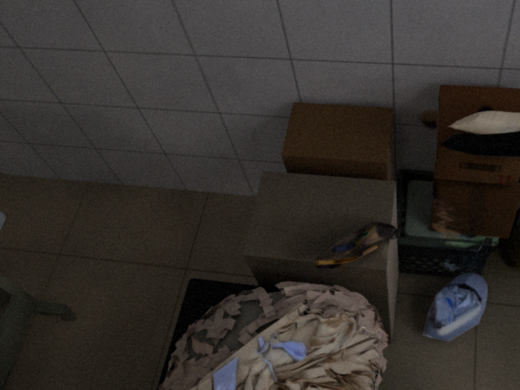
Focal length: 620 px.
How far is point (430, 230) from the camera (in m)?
2.279
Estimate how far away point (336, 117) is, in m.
2.094
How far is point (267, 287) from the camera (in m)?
2.020
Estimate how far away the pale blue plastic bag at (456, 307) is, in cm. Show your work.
Actual size ~ 27.5 cm
Endpoints: (444, 340), (471, 272)
Size in pixels = sqrt((471 - 444)**2 + (340 - 272)**2) = 73 px
Depth = focal length * actual size / size in pixels = 620 * 27.5 / 73 = 233.6 cm
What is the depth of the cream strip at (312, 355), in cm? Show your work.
Actual size ~ 17.6 cm
Endpoints: (279, 373), (341, 341)
Size in pixels = sqrt((341 - 279)**2 + (373 - 341)**2) = 70 px
Depth = focal length * actual size / size in pixels = 620 * 17.6 / 70 = 155.9 cm
